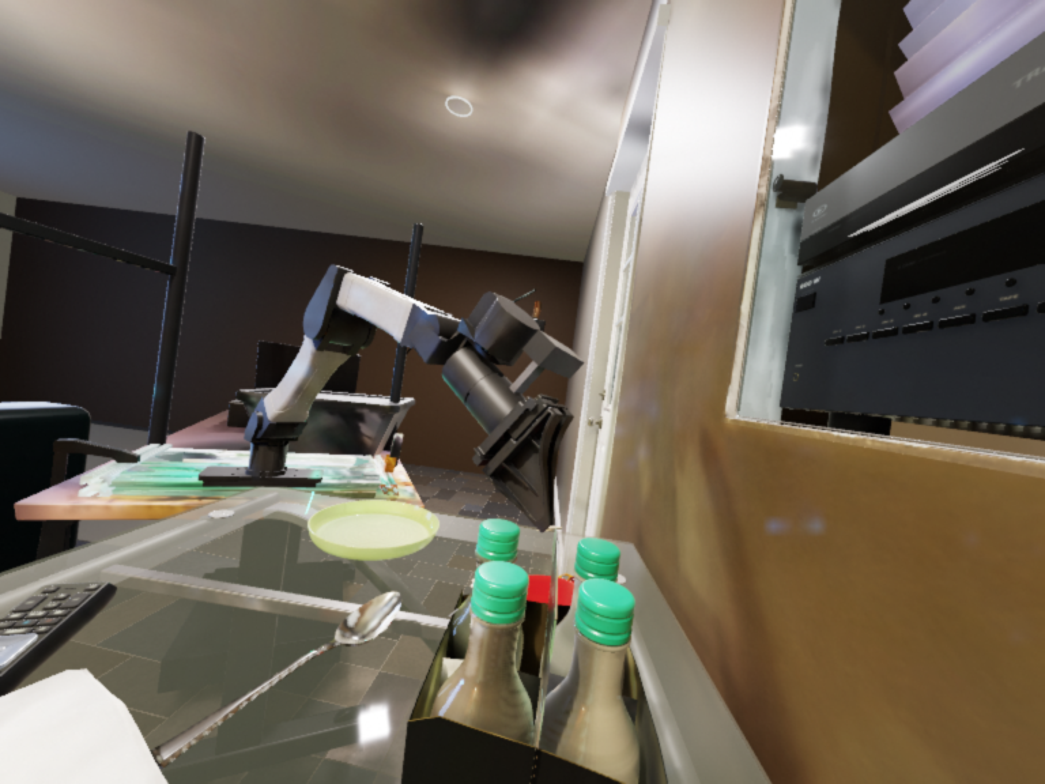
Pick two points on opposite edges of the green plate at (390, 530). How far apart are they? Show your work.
Actual span ~ 18.3 cm
Edge pixels: (309, 530), (437, 530)
Span in pixels = 437 - 309 = 128 px
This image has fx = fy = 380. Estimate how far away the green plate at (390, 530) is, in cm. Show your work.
Distance from the camera = focal length * actual span / span in pixels = 380 * 18.3 / 128 = 54.3 cm
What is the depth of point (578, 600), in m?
0.176
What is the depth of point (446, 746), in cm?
15.7
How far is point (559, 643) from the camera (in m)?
0.222
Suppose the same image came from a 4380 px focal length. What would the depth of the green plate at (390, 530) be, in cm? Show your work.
Distance from the camera = focal length * actual span / span in pixels = 4380 * 18.3 / 128 = 626.2 cm
